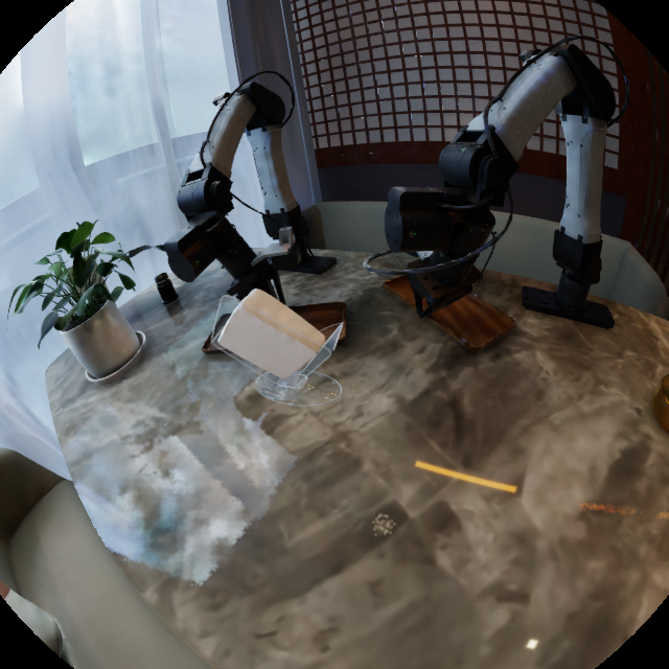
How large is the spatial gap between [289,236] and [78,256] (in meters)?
0.402

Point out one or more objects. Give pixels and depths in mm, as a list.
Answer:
- potted plant [89, 329]: 384 mm
- clear napkin holder [256, 330]: 279 mm
- plant pot saucer [119, 374]: 439 mm

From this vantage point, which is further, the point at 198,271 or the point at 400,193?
the point at 198,271

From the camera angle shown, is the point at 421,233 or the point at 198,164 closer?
the point at 421,233

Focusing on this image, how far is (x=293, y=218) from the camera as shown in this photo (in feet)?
1.986

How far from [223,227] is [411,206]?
0.304 meters

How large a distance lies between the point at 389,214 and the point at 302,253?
15.91 inches

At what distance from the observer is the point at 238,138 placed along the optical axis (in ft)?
1.349

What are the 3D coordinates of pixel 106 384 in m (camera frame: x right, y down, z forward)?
(-0.434, 0.094, 0.431)

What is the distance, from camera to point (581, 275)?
34.6 cm

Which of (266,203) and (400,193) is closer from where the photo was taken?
(400,193)

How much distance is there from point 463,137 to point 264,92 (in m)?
0.387

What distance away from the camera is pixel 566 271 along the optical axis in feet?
1.324

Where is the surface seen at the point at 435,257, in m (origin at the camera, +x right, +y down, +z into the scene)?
(0.130, -0.099, 0.353)

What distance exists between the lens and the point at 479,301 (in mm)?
475

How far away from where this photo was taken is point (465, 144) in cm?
24.8

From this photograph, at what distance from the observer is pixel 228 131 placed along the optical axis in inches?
15.10

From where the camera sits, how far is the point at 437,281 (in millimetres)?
368
